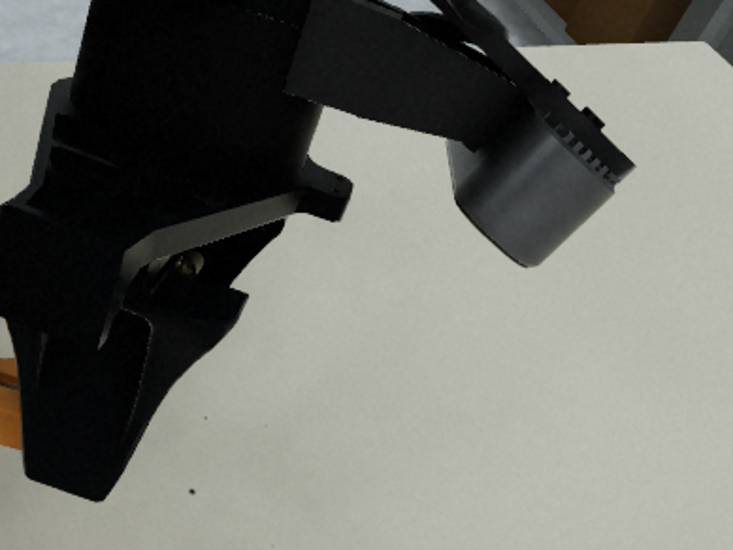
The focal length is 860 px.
What's the straight distance from pixel [268, 145] over to pixel [684, 404]? Use cm. Leave out the unit.
31.9

If you measured straight from pixel [230, 475] to pixel [168, 454] with a ruler, what would you get? Use cm. Leave out the unit.
2.6

Work out how far pixel [684, 404] is from the camera's viewpoint. Use cm. Leave out the unit.
43.6

Can you tell if pixel [268, 145] is more than 40 cm away from the camera?
Nope.

